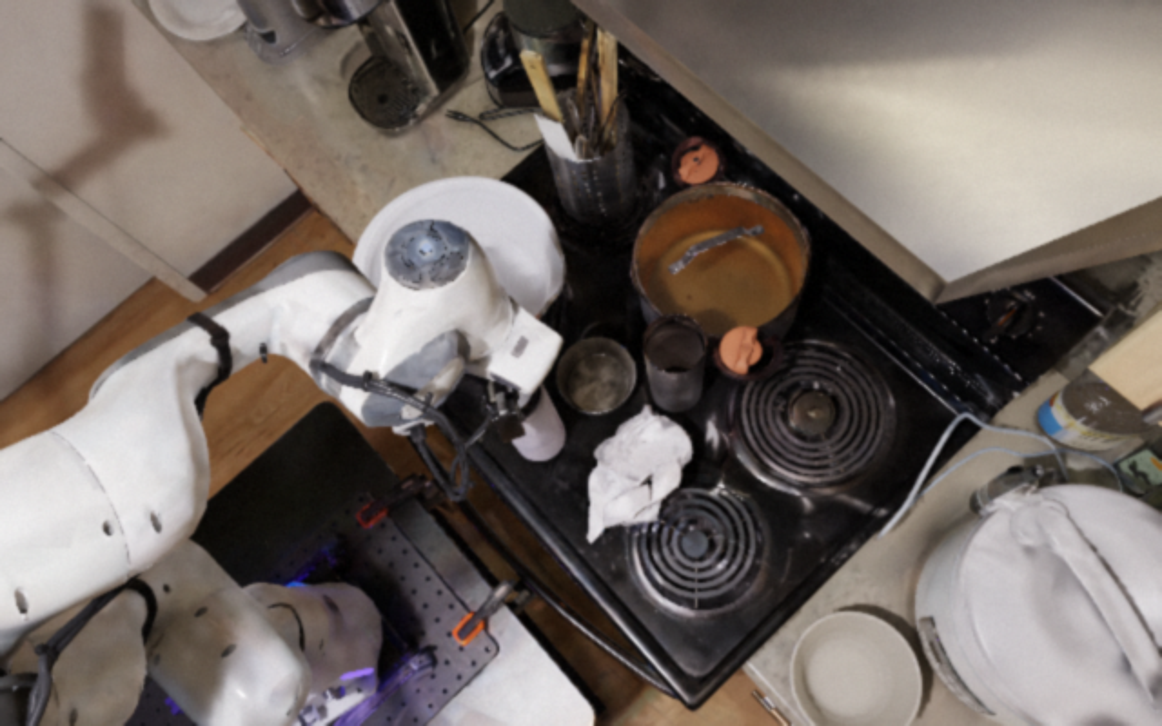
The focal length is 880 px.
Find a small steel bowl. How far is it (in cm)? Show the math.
Location: (610, 374)
Endpoints: (568, 403), (624, 347)
Apparent size = √((624 − 568)² + (403 − 347)²) = 79 px
True size ≈ 11.2 cm
Distance = focal length × true size ÷ apparent size = 880 × 11.2 ÷ 79 = 124.8 cm
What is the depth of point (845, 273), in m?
1.25
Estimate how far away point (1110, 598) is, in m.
0.87
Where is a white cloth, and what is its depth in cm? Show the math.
Location: (663, 447)
Endpoints: (590, 541), (667, 418)
Apparent size = √((667 − 590)² + (541 − 418)²) = 145 px
True size ≈ 19.2 cm
Distance = focal length × true size ÷ apparent size = 880 × 19.2 ÷ 145 = 116.5 cm
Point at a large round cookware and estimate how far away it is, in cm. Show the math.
Location: (718, 271)
Endpoints: (642, 222), (802, 293)
Apparent size = √((802 − 642)² + (293 − 222)²) = 175 px
True size ≈ 22.9 cm
Distance = focal length × true size ÷ apparent size = 880 × 22.9 ÷ 175 = 115.2 cm
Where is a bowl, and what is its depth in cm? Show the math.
Location: (865, 690)
Endpoints: (790, 668), (920, 668)
Apparent size = 920 − 790 = 130 px
True size ≈ 15.2 cm
Distance = focal length × true size ÷ apparent size = 880 × 15.2 ÷ 130 = 102.9 cm
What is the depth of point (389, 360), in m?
0.71
